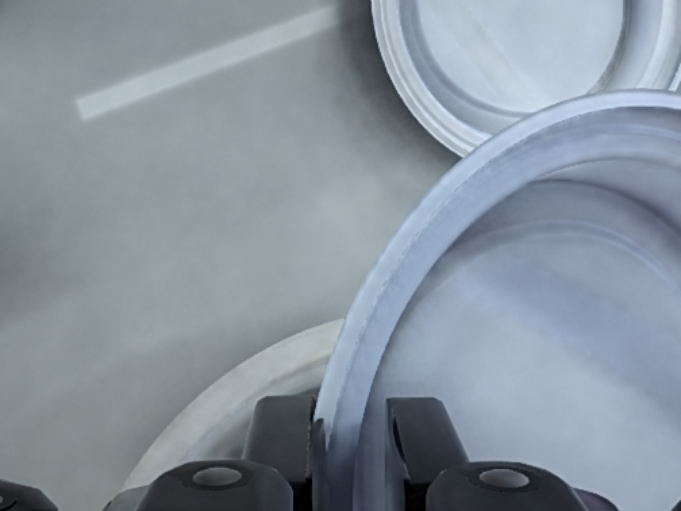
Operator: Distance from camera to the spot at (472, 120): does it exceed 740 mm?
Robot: No.
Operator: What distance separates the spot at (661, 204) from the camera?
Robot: ~169 mm.
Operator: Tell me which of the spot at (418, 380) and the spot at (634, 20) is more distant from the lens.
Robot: The spot at (634, 20).
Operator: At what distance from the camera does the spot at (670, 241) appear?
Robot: ~173 mm.
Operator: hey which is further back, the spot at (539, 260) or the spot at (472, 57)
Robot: The spot at (472, 57).
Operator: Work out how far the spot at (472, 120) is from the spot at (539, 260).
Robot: ~180 mm.
